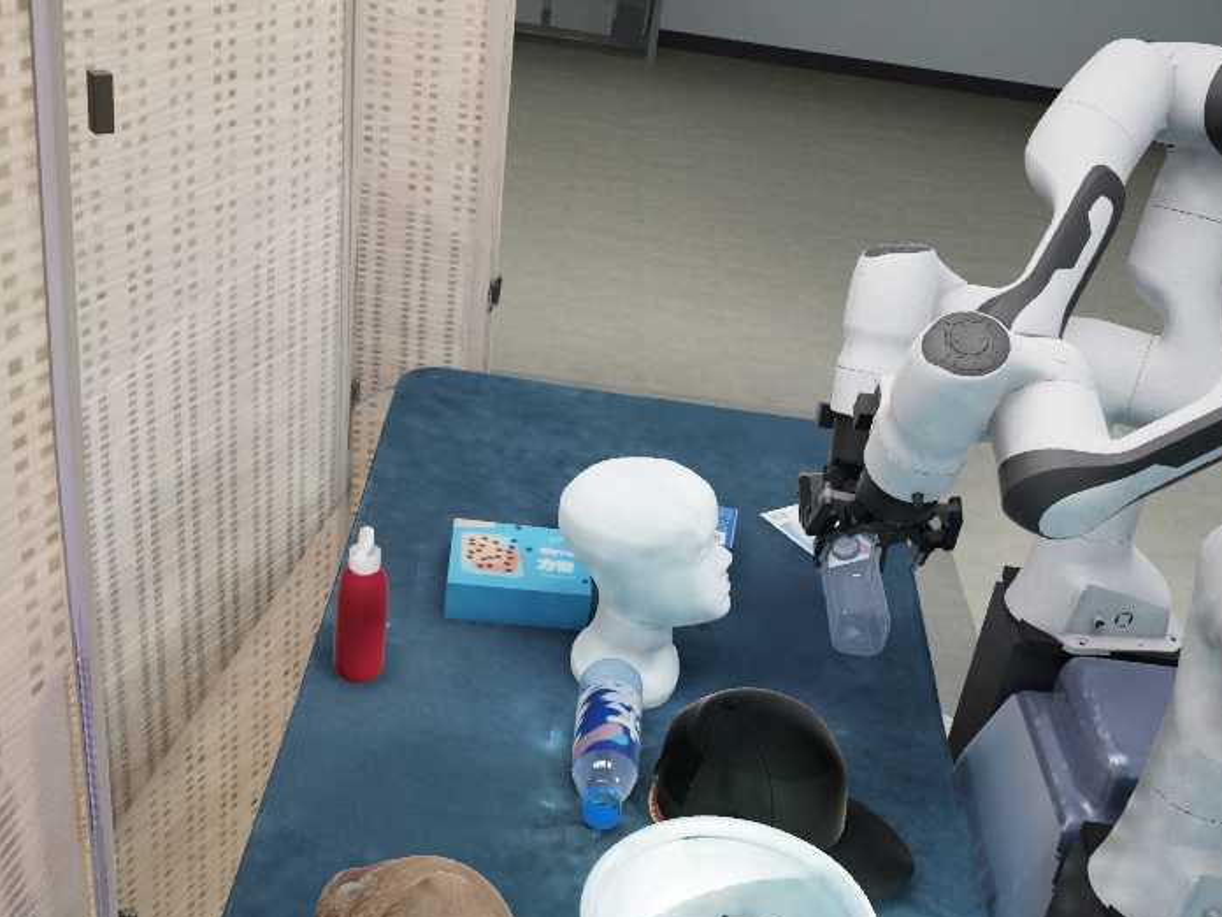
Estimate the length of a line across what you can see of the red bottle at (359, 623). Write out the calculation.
True size: about 5.3 cm
Endpoints: (335, 622), (385, 625)
Size in the image = sqrt((385 - 335)^2 + (625 - 622)^2) = 50 px
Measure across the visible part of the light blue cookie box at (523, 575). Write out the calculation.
True size: about 16.7 cm
Endpoints: (448, 568), (591, 582)
Size in the image = sqrt((591 - 448)^2 + (582 - 568)^2) = 144 px
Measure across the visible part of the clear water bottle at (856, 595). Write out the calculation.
True size: about 5.8 cm
Endpoints: (827, 600), (884, 591)
Size in the image = sqrt((884 - 827)^2 + (600 - 591)^2) = 58 px
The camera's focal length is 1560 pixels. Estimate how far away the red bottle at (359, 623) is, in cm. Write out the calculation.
Depth = focal length * true size / size in the image = 1560 * 5.3 / 50 = 165.4 cm
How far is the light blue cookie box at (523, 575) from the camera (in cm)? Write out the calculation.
Depth = focal length * true size / size in the image = 1560 * 16.7 / 144 = 180.9 cm
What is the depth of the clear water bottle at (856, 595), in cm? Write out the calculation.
Depth = focal length * true size / size in the image = 1560 * 5.8 / 58 = 156.0 cm
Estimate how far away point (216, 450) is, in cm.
177.3
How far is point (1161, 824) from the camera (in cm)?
148.0
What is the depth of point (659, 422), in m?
2.308
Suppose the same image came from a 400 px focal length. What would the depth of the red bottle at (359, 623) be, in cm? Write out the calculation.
Depth = focal length * true size / size in the image = 400 * 5.3 / 50 = 42.4 cm
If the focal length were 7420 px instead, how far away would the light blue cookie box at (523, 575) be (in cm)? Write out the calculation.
Depth = focal length * true size / size in the image = 7420 * 16.7 / 144 = 860.5 cm
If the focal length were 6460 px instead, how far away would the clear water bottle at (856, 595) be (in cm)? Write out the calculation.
Depth = focal length * true size / size in the image = 6460 * 5.8 / 58 = 646.0 cm
